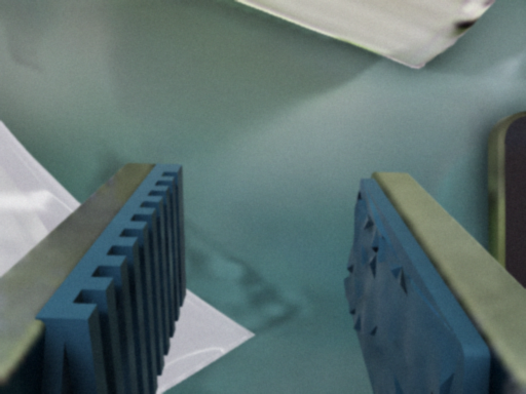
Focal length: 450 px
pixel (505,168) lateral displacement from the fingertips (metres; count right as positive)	0.088
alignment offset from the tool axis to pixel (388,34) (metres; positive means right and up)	[0.044, 0.029]
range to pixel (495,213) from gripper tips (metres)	0.127
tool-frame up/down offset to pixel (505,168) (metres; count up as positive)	-0.017
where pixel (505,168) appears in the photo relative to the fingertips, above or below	above
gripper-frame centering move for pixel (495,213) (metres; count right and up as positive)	[0.085, -0.033]
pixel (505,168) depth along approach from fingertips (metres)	0.091
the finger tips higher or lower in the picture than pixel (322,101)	lower
